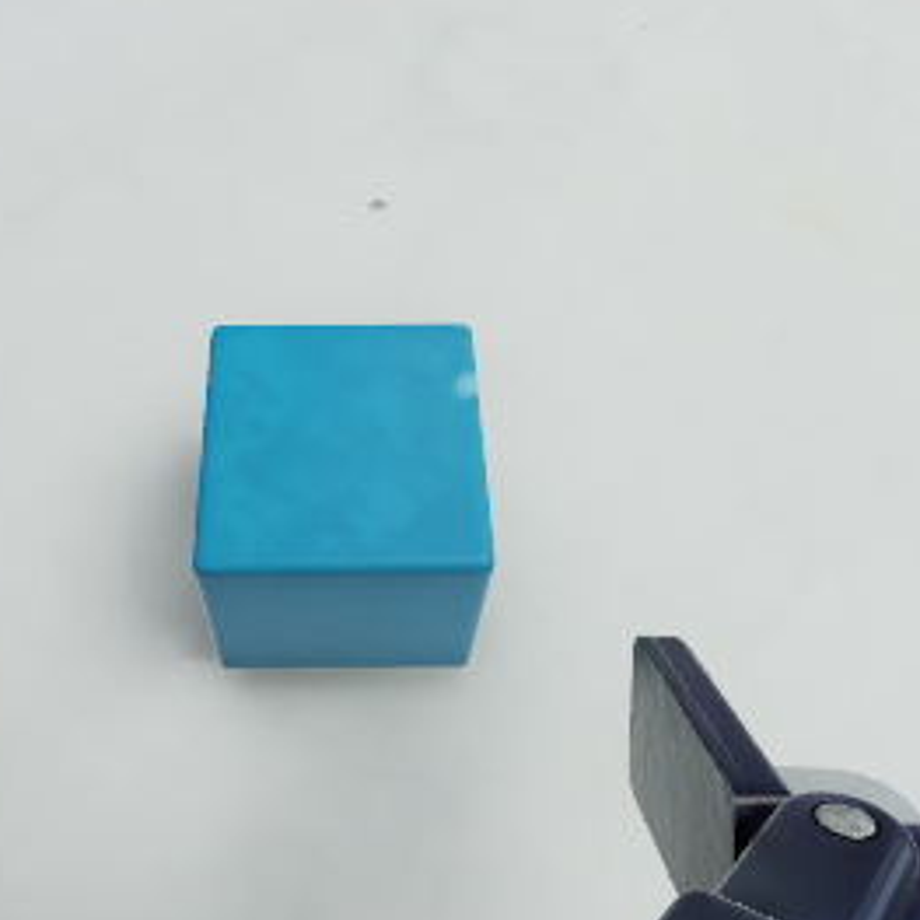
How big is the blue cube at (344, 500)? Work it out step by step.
Physical span ≈ 6.6 cm
Edges: (344, 326), (344, 668)
Apparent span = 668 - 326 = 342 px
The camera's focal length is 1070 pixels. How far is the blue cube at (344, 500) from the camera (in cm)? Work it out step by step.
Depth = focal length * physical span / apparent span = 1070 * 6.6 / 342 = 20.6 cm
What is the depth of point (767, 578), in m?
0.224
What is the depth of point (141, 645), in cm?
21.6
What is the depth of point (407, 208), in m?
0.288
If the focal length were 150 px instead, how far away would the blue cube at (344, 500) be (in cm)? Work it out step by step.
Depth = focal length * physical span / apparent span = 150 * 6.6 / 342 = 2.9 cm
